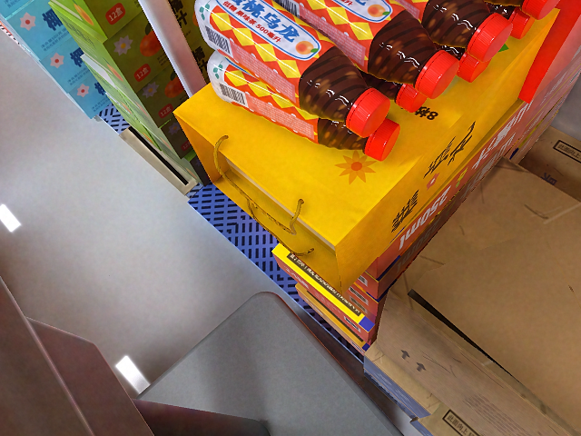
What distance is the stacked tea bottle at (270, 35) from the camera at? Report lengths in inches. 16.2
I'd like the distance from the camera to the white rack post at (172, 34). Report lengths in inches. 37.9
How much distance separates the camera from the spot at pixel (106, 34)? Report lengths in inches. 41.7
I'm trying to tell which is farther from the camera, the spot at pixel (191, 157) or the spot at pixel (344, 232). spot at pixel (191, 157)
Who is nearer to the camera, the spot at pixel (25, 44) or the spot at pixel (66, 356)? spot at pixel (66, 356)
Which object lies further away from the lens, the spot at pixel (348, 274) or the spot at pixel (398, 174)? spot at pixel (348, 274)
